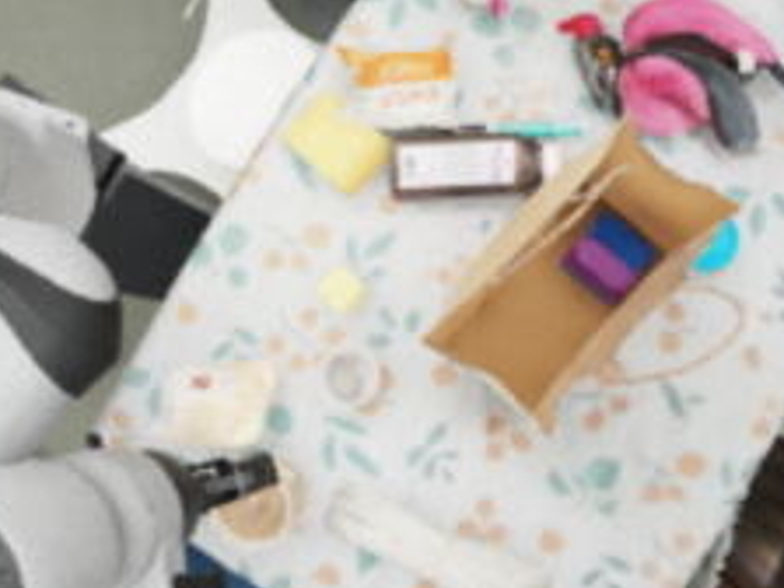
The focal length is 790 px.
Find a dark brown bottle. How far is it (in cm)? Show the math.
Location: (411, 173)
Endpoints: (388, 168), (541, 168)
Size in the image = 541 − 388 = 153 px
Physical size ≈ 14.4 cm
Distance from the camera = focal length × physical size / size in the image = 790 × 14.4 / 153 = 74.4 cm
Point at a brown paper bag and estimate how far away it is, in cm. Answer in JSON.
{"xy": [558, 327], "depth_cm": 75.4}
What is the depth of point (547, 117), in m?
0.78
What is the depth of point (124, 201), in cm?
80.0
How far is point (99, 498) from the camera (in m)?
0.36
